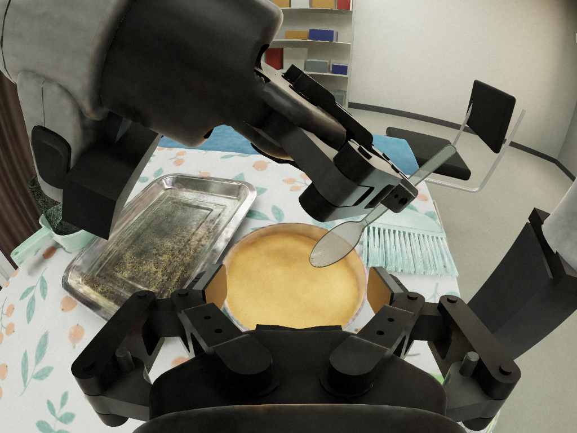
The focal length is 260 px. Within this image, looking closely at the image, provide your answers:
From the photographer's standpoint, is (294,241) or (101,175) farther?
(294,241)

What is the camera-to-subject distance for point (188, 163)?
44.6 cm

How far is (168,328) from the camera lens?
0.097 meters

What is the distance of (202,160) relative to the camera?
0.448 m

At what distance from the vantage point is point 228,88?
0.233ft

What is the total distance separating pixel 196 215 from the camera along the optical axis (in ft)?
1.078

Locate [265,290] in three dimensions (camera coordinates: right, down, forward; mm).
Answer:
(-19, 58, 196)

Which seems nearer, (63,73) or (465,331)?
(63,73)

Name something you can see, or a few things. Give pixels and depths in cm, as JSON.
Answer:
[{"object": "grey spoon", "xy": [329, 252], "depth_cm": 19.5}, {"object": "black mesh pen holder", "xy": [66, 224], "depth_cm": 30.4}, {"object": "mint green brush", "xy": [414, 220], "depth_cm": 31.2}]

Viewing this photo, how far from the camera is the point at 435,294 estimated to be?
23.2 cm

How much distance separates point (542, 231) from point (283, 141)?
469 millimetres

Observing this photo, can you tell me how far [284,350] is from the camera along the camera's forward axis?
7.1cm

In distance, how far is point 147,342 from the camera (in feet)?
0.300

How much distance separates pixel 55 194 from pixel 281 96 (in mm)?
114

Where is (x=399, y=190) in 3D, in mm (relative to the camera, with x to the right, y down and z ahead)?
(64, -15, 137)

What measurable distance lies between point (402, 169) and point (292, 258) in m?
0.332

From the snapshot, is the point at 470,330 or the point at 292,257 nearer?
the point at 470,330

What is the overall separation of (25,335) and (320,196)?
360 millimetres
